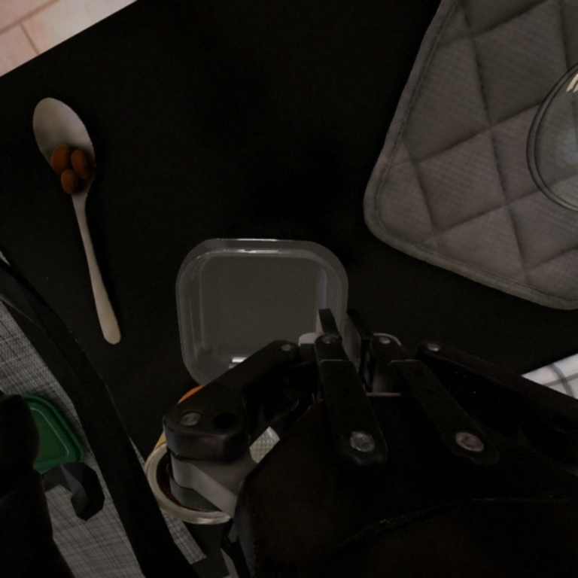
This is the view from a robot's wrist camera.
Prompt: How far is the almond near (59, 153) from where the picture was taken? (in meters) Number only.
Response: 0.192

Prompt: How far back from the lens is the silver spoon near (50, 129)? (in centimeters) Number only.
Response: 19.0

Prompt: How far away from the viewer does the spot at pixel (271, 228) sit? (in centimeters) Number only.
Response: 22.0

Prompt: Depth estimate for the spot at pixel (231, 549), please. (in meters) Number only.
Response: 0.069

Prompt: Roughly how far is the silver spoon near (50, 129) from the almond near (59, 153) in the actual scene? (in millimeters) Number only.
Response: 15

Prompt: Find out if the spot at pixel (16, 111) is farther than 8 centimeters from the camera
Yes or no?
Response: Yes

